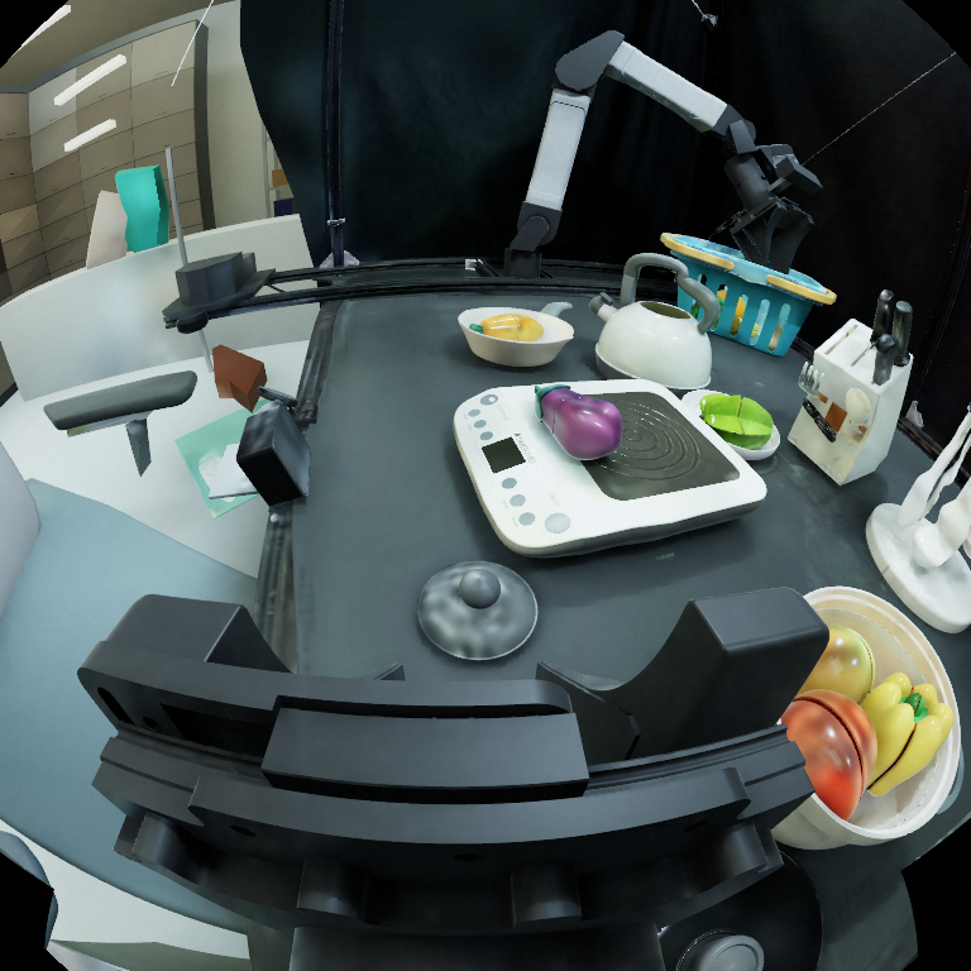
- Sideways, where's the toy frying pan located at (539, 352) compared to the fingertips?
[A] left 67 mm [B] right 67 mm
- B
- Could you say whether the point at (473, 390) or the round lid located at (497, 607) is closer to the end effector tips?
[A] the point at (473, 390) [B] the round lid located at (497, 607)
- B
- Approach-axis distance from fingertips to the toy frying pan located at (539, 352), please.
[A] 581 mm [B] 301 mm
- B
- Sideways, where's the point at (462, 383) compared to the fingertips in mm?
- Left 5 mm.
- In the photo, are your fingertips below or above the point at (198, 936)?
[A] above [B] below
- A
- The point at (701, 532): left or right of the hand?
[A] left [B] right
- B
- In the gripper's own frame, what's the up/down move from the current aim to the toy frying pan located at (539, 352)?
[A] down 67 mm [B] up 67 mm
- B
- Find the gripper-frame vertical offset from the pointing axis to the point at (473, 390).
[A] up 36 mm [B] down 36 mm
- A
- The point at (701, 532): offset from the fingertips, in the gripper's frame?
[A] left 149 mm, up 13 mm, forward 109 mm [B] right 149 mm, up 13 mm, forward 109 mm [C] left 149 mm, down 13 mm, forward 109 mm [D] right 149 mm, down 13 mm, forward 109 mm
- D
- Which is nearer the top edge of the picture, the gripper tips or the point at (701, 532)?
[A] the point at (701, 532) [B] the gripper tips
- A
